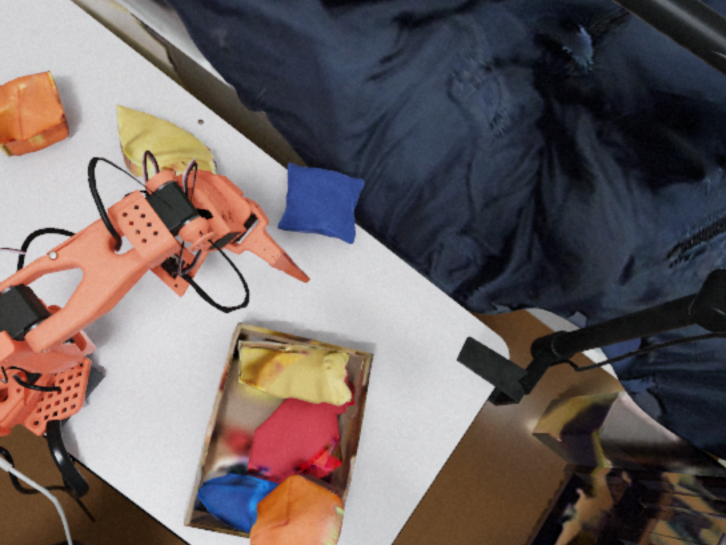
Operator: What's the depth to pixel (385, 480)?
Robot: 81.2 centimeters
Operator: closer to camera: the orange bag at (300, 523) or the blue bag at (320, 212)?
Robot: the orange bag
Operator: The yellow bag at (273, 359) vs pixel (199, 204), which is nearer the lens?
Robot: pixel (199, 204)
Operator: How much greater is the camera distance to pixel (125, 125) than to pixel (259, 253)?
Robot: 13.7 centimeters
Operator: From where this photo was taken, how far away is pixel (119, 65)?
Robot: 86.1 centimeters
